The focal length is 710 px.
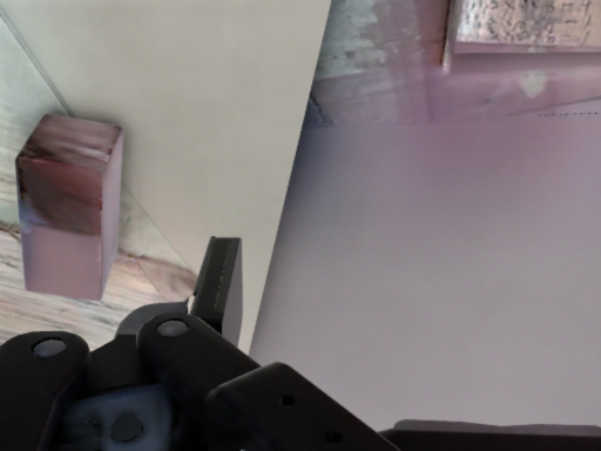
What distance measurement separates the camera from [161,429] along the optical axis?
0.373 feet

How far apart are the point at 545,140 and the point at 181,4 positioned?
0.23 m

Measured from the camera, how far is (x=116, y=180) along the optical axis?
41.2 cm

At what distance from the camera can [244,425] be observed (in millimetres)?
90

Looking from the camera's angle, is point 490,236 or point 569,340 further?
point 569,340

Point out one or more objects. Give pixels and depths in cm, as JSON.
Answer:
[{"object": "pinkish block", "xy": [83, 250], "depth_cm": 39.9}]

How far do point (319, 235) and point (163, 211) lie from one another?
0.347ft

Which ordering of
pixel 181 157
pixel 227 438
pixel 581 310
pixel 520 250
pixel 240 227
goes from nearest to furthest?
pixel 227 438 < pixel 181 157 < pixel 240 227 < pixel 520 250 < pixel 581 310

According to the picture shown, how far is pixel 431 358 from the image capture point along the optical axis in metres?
0.55

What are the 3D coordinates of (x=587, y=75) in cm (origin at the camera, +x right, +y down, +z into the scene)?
(16.5, -8.6, 40.8)

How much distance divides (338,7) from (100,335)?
287 mm

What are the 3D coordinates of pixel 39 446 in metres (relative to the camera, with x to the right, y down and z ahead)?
(-0.034, 0.028, 0.091)

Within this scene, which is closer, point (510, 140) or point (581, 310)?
point (510, 140)

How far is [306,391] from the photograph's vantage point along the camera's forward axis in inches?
3.70

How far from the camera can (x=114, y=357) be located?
117mm

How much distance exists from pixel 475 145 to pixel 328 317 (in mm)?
172

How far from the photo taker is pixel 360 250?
1.598 ft

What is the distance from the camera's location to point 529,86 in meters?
0.41
